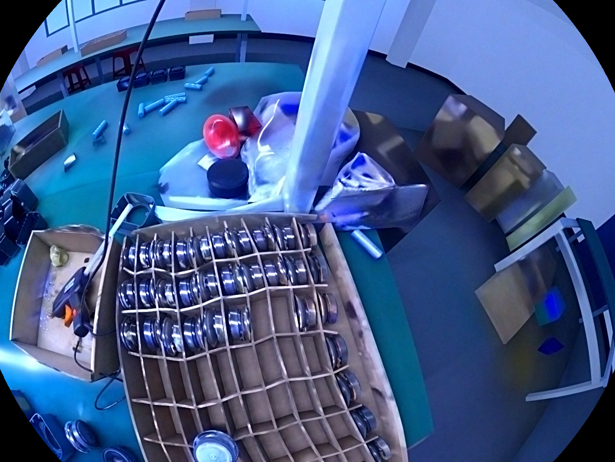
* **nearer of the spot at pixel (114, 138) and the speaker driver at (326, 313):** The speaker driver at (326, 313).
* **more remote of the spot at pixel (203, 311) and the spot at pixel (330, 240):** The spot at pixel (330, 240).
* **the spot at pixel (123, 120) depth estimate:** 11.1cm.
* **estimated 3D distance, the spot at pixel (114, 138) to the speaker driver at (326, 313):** 64.7cm.
